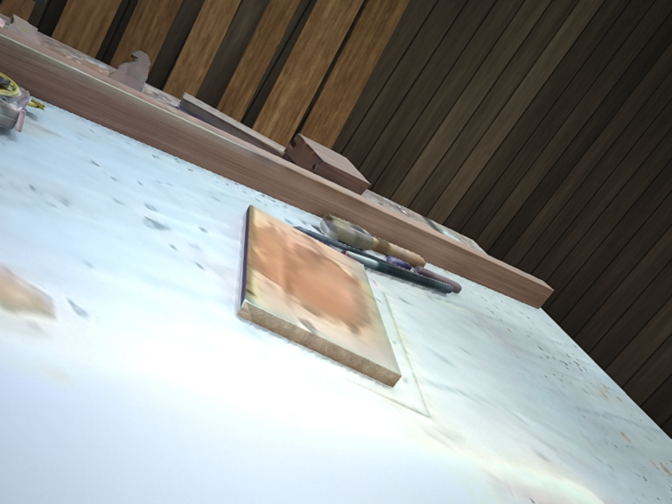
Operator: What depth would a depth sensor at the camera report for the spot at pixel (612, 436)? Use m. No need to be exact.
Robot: 0.78 m.
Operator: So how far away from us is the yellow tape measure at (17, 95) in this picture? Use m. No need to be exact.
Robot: 0.56 m.
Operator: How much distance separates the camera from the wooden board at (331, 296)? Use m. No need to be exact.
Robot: 0.61 m.
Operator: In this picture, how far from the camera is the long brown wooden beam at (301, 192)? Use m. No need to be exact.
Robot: 0.83 m.
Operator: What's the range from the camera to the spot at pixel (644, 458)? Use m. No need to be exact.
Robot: 0.78 m.
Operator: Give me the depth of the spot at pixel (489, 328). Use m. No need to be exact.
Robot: 0.87 m.
